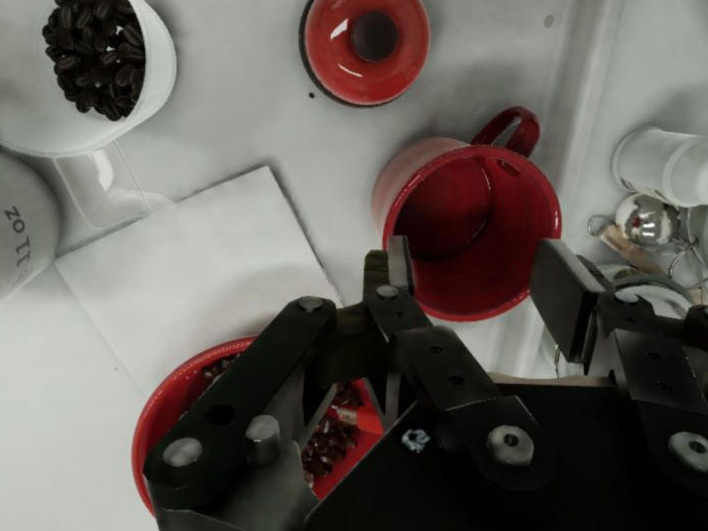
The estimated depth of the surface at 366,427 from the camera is 30.6 centimeters.
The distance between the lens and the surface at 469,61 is 29.9 centimeters.
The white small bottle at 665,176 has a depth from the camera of 28.8 centimeters.
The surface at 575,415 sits 9.1 centimeters from the camera.
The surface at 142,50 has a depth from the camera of 26.6 centimeters.
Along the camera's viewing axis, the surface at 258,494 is 8.1 centimeters out.
